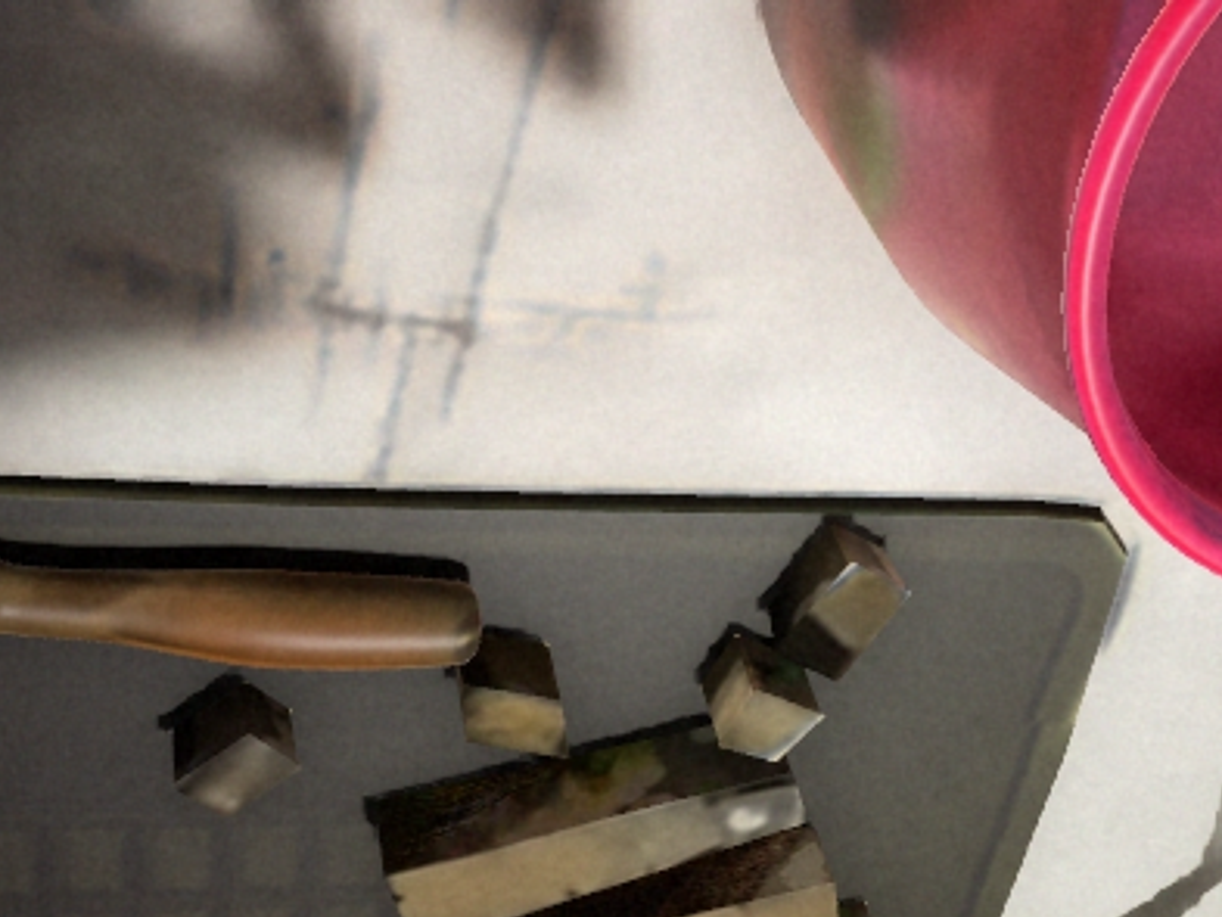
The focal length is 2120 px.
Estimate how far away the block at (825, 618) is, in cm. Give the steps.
Physical size ≈ 2.4 cm
Edges: (793, 661), (879, 547)
Apparent size = √((879 − 793)² + (661 − 547)²) = 143 px
Depth = focal length × physical size ÷ apparent size = 2120 × 2.4 ÷ 143 = 35.6 cm
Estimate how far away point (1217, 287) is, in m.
0.31
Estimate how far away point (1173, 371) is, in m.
0.30
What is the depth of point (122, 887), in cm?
35.6
